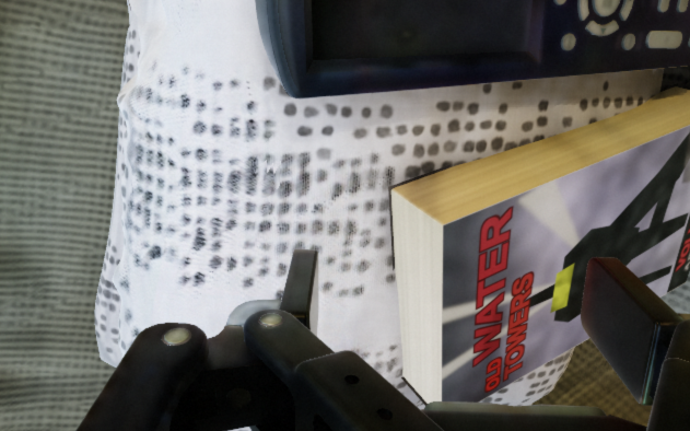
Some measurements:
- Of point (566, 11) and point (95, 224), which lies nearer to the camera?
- point (566, 11)
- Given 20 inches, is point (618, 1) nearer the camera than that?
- yes
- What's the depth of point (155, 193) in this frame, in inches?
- 8.9 inches
